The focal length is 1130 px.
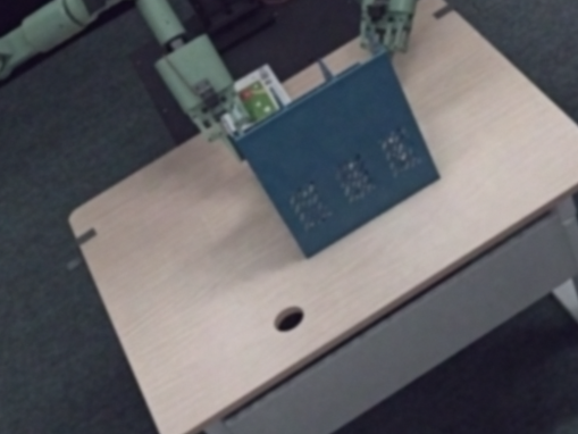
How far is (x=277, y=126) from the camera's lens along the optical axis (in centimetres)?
162.7

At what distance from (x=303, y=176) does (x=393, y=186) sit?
0.16 m

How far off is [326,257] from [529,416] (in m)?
0.67

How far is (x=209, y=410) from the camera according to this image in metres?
1.68

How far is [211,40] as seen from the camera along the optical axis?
2745mm

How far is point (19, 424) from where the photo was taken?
2.73 metres

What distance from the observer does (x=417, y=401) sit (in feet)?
7.62

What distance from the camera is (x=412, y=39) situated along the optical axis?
2.06m

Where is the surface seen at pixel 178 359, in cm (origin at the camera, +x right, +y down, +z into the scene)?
(-17.0, 22.2, 177.2)

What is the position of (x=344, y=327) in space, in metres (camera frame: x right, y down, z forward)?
(0.083, 0.166, 1.683)

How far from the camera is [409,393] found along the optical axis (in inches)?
92.24

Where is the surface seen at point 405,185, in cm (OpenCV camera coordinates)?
(18.6, -5.0, 178.6)

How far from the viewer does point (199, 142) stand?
2102 mm

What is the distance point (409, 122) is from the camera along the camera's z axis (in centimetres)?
171.1
